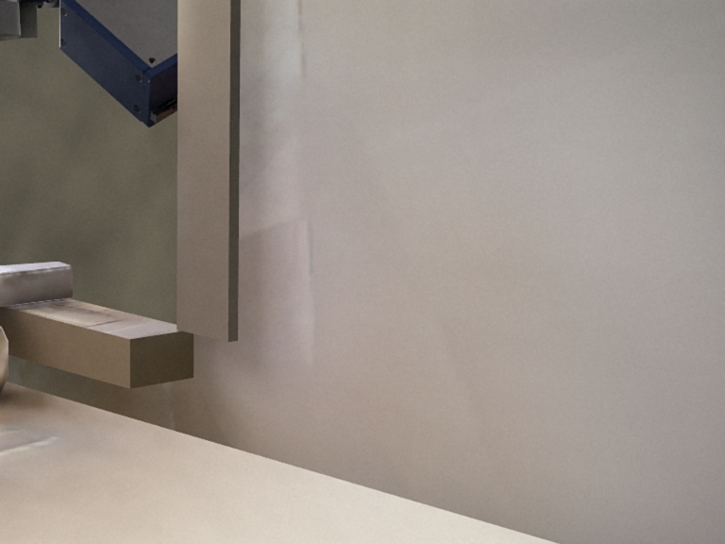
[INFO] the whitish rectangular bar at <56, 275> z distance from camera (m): 1.42
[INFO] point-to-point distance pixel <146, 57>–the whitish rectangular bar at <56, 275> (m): 0.14
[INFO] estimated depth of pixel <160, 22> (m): 1.41
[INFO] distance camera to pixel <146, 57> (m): 1.39
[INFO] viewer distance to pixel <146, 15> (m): 1.41
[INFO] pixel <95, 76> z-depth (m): 1.43
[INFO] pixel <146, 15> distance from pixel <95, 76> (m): 0.05
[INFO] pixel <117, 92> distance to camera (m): 1.42
